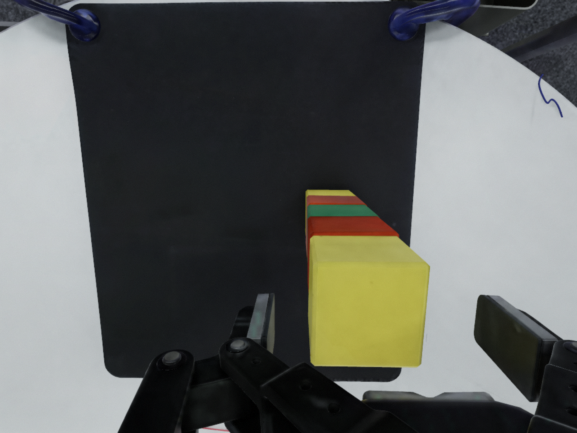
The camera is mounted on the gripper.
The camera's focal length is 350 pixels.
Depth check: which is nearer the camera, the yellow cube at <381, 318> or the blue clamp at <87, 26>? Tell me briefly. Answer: I'd say the yellow cube.
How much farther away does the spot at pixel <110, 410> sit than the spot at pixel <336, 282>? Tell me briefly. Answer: Roughly 30.8 cm.
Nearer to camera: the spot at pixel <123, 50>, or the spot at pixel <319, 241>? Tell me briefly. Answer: The spot at pixel <319, 241> is closer.
